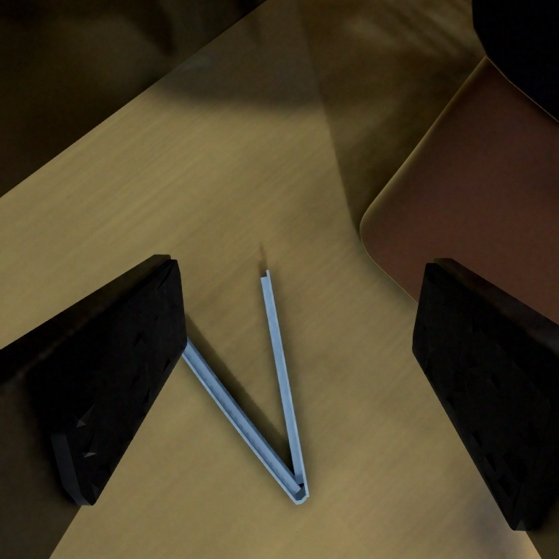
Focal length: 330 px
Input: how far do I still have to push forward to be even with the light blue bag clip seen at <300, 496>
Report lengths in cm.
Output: The light blue bag clip seen at <300, 496> is 6.1 cm ahead.
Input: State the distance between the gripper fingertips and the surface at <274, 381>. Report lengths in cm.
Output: It's 14.4 cm.
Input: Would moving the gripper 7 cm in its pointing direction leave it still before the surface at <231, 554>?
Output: No.
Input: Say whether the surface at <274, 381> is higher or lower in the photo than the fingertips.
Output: In the photo, the surface at <274, 381> appears lower than the fingertips.
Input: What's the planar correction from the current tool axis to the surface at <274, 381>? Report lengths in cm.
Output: The alignment correction needed for the surface at <274, 381> in the gripper's own frame is 1.4 cm to the left and 10.3 cm down.
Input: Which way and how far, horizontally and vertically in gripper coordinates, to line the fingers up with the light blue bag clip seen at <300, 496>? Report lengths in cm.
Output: The sideways and vertical offset from the gripper's axis to the light blue bag clip seen at <300, 496> is 0.4 cm to the right and 15.2 cm down.
